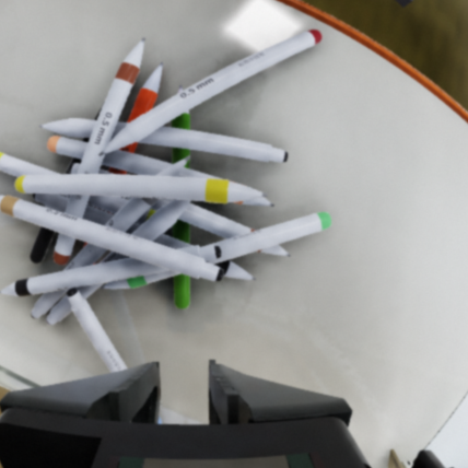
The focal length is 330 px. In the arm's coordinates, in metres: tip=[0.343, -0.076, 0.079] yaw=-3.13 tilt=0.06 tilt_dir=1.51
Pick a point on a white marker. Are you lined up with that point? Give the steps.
White marker: pixel (72, 186)
Going straight down, the gripper lands at: (189, 311)
Gap right in the image ≈ -0.053 m
Gap up in the image ≈ 0.078 m
Image right, in the arm's axes = (cos(yaw), sin(yaw)) = (cos(-3.13), sin(-3.13)) = (-1.000, -0.012)
Image up, in the arm's axes = (-sin(yaw), cos(yaw)) = (0.012, -1.000)
Move = gap right × image right + gap up × image up = -0.053 × (-1.000, -0.012) + 0.078 × (0.012, -1.000) = (0.054, -0.077) m
Goal = tip + move = (0.343, -0.076) + (0.054, -0.077) = (0.397, -0.153) m
Length of the move = √(0.054² + (-0.077)²) = 0.094 m
Lined up (within 0.02 m)? 0.094 ≥ 0.02, so no
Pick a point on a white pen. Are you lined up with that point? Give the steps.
White pen: pixel (194, 141)
Going straight down, the gripper lands at: (189, 311)
Gap right in the image ≈ 0.003 m
Gap up in the image ≈ 0.098 m
Image right, in the arm's axes = (cos(yaw), sin(yaw)) = (cos(-3.13), sin(-3.13)) = (-1.000, -0.012)
Image up, in the arm's axes = (-sin(yaw), cos(yaw)) = (0.012, -1.000)
Move = gap right × image right + gap up × image up = 0.003 × (-1.000, -0.012) + 0.098 × (0.012, -1.000) = (-0.002, -0.098) m
Goal = tip + move = (0.343, -0.076) + (-0.002, -0.098) = (0.341, -0.174) m
Length of the move = √((-0.002)² + (-0.098)²) = 0.098 m
Lined up (within 0.02 m)? 0.098 ≥ 0.02, so no
